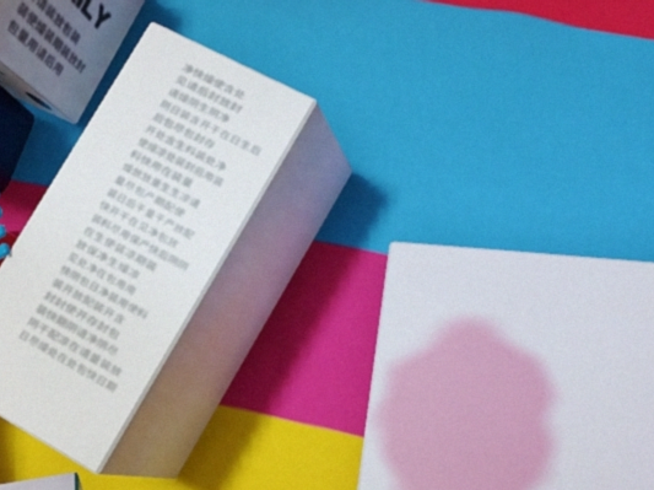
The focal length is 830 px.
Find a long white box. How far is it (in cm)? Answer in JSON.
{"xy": [158, 181], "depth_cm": 16.7}
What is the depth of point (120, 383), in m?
0.16
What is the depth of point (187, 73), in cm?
17.0
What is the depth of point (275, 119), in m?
0.17
